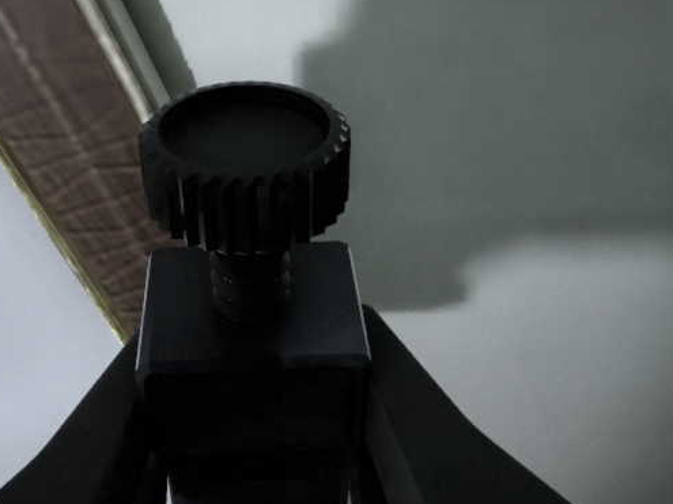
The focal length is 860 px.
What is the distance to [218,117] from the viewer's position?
8.6 cm

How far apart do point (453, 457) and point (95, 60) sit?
0.075 metres

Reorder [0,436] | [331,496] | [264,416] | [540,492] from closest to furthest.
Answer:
[540,492] < [264,416] < [331,496] < [0,436]

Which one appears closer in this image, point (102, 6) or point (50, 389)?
point (102, 6)

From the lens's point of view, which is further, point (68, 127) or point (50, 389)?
point (50, 389)

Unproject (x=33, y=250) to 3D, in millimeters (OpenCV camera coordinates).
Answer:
(-52, 0, 144)

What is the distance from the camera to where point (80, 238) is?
0.449ft

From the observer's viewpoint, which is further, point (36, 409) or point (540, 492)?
point (36, 409)

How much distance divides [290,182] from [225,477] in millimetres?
56

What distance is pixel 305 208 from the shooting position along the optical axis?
77 millimetres

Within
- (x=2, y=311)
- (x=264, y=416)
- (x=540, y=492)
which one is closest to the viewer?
(x=540, y=492)

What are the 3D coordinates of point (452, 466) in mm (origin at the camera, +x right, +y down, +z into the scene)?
(9, 18, 73)

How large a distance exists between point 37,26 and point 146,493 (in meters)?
0.063

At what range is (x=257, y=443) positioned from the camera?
9.4cm

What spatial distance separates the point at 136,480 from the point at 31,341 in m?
0.077

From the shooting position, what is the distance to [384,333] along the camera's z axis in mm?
101

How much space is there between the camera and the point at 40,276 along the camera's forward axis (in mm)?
147

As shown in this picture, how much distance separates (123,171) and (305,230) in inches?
2.36

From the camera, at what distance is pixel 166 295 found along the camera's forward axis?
95 mm

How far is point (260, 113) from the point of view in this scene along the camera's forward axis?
0.284 feet

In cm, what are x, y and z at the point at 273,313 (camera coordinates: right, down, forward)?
(-0.7, 0.7, 9.2)

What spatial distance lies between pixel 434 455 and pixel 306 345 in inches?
0.79

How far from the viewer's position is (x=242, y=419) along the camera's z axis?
0.301ft
